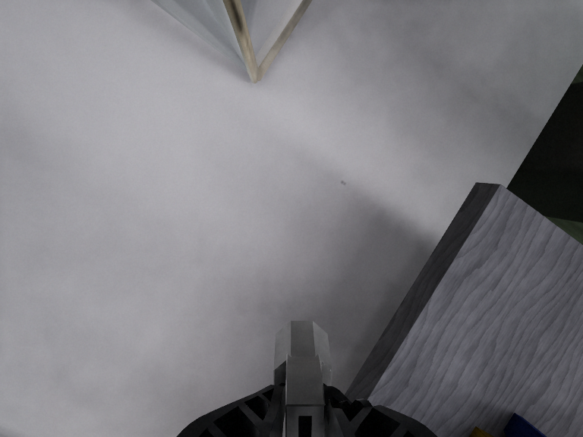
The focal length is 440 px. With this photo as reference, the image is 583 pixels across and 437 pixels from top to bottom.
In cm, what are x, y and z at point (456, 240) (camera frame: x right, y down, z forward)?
(6.6, 0.9, 17.6)

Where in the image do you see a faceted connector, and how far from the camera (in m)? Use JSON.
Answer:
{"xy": [307, 359], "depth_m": 0.117}

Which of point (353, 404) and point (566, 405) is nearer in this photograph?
point (353, 404)

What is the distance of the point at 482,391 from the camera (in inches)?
7.16

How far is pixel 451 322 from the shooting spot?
6.88 inches

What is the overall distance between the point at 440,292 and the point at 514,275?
0.032 metres

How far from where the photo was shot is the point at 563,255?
0.181m

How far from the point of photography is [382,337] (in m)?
0.186

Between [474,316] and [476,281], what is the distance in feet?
0.047

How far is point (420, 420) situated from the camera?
178mm

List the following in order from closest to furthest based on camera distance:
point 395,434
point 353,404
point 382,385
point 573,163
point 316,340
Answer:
1. point 395,434
2. point 353,404
3. point 316,340
4. point 382,385
5. point 573,163

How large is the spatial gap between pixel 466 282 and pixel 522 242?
0.093 ft

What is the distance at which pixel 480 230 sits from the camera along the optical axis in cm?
17.2

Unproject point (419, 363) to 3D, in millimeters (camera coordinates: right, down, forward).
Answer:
(50, 57, 174)

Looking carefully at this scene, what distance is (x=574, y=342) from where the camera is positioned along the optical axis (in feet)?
0.617

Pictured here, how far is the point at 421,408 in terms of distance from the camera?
17.7 centimetres

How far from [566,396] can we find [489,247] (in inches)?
3.10

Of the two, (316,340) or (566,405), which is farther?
(566,405)
